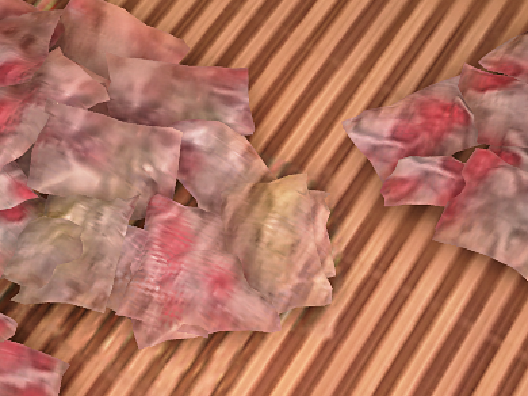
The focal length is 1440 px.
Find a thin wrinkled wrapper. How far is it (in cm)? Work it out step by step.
Pixel: (100, 151)
Endpoints: (34, 145), (175, 179)
Apparent size = √((175 - 34)² + (179 - 145)²) = 145 px
Physical size ≈ 4.4 cm
Distance = focal length × physical size / apparent size = 1440 × 4.4 / 145 = 43.7 cm
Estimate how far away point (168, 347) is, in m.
0.414
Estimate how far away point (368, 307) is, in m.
0.421
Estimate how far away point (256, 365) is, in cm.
41.1
